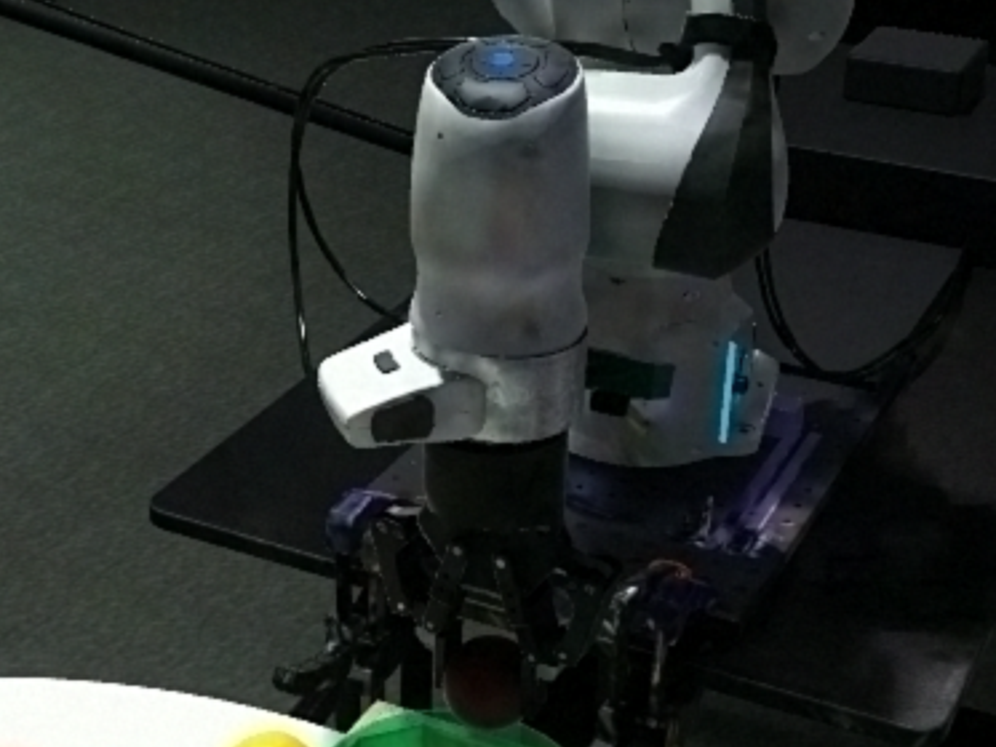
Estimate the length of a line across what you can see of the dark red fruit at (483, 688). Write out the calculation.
Physical span ≈ 5.1 cm
Opposite edges: (483, 634), (483, 730)
Span in the image = 730 − 634 = 96 px
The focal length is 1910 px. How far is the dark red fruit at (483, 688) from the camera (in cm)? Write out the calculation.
Distance = focal length × physical span ÷ span in the image = 1910 × 5.1 ÷ 96 = 101.5 cm
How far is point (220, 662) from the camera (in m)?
2.564
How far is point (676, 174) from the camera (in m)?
0.932
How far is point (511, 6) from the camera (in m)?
1.282
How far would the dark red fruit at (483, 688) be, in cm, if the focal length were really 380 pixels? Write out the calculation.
Distance = focal length × physical span ÷ span in the image = 380 × 5.1 ÷ 96 = 20.2 cm
